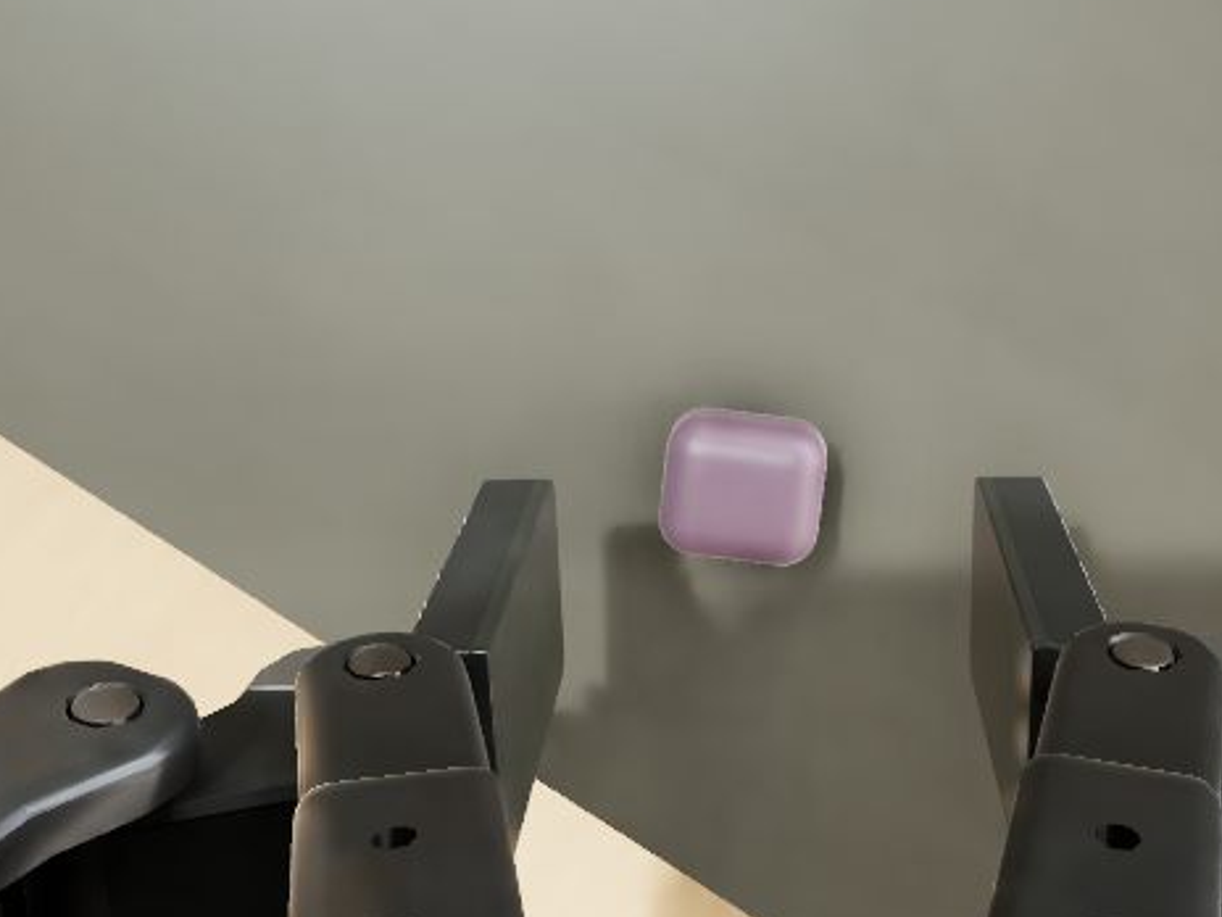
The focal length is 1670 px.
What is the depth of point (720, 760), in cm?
20.3
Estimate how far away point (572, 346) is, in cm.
19.3
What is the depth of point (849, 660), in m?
0.200
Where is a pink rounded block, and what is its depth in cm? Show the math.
Pixel: (759, 465)
Endpoints: (663, 476), (821, 496)
Size in pixels = √((821 − 663)² + (496 − 476)²) = 159 px
Actual size ≈ 1.8 cm
Depth = focal length × actual size / size in pixels = 1670 × 1.8 / 159 = 18.9 cm
